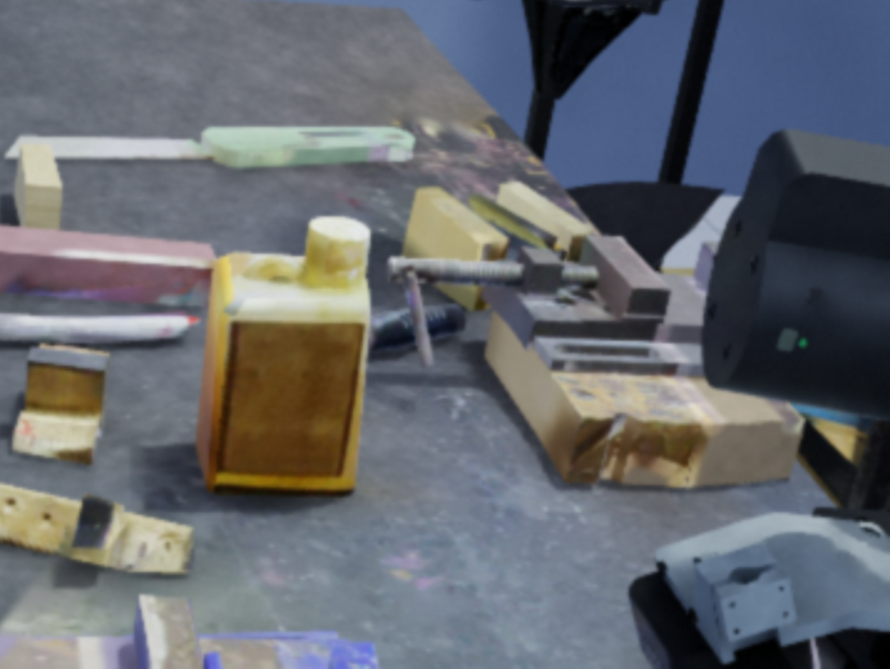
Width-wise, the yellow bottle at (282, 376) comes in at nine centimetres.
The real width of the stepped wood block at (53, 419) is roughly four centimetres.
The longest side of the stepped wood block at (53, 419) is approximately six centimetres.
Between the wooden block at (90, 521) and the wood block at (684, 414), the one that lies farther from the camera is the wood block.
